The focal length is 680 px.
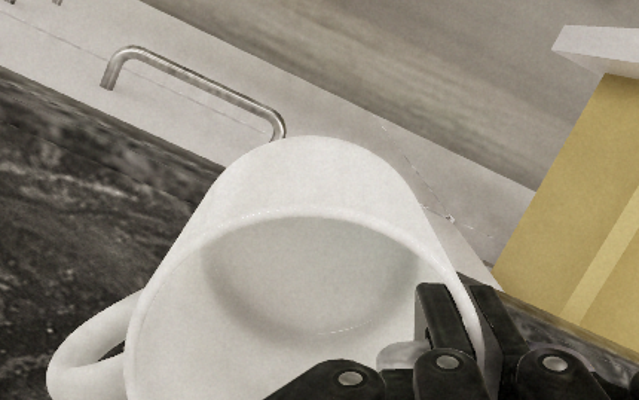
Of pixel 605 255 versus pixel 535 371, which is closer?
pixel 535 371

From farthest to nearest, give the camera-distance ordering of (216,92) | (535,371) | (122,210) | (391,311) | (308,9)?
1. (308,9)
2. (216,92)
3. (122,210)
4. (391,311)
5. (535,371)

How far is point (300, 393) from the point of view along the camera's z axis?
11.3 cm

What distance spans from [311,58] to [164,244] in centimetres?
87.8

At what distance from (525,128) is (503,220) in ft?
1.953

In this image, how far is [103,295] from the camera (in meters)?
0.287

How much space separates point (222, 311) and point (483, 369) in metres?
0.103

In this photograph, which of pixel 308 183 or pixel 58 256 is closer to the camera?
pixel 308 183

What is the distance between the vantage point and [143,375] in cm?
15.2

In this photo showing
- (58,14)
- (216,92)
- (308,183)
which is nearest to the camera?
(308,183)

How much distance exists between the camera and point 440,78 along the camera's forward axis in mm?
1138

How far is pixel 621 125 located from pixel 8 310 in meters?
0.344

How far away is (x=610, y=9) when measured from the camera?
1.117m

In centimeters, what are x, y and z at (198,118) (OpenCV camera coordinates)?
(-7.7, -5.2, 43.1)

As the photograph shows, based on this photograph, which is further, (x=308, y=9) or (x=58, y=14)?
(x=308, y=9)

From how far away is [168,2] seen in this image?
109.0cm

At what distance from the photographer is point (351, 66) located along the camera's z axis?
1.127 metres

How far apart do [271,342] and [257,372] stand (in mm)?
20

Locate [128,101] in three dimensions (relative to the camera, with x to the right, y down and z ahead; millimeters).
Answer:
(-108, -55, 385)

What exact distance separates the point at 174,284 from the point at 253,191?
4.3 centimetres

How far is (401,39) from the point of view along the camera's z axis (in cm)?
111.8

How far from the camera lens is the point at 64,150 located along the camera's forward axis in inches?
10.63

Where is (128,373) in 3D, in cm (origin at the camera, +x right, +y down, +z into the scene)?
(-4.1, 3.7, 14.6)
